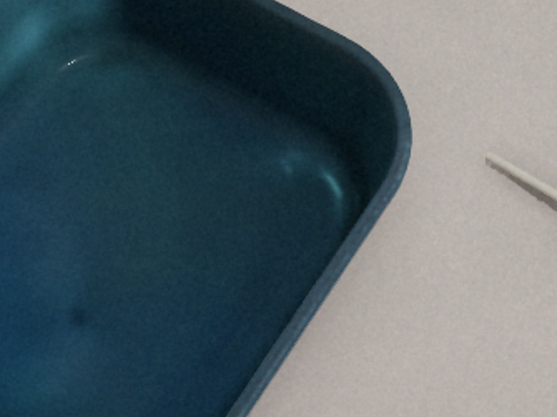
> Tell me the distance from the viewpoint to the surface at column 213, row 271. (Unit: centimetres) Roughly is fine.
about 59 centimeters
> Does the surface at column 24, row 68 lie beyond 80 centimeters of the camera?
no
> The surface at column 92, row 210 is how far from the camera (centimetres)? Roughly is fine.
about 60 centimeters
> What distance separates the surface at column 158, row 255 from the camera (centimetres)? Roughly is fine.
about 59 centimeters
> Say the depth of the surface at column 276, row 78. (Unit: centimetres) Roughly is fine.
about 60 centimeters
